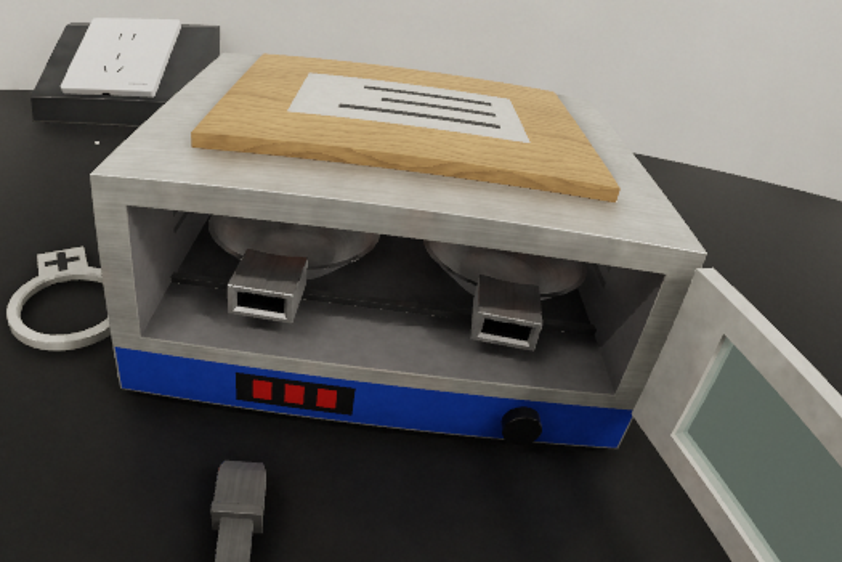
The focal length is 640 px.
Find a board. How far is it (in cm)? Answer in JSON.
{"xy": [385, 130], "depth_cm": 22.4}
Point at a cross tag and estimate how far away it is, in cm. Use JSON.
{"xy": [64, 270], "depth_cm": 30.2}
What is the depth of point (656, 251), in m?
0.189
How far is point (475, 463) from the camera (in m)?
0.235
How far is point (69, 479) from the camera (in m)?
0.207
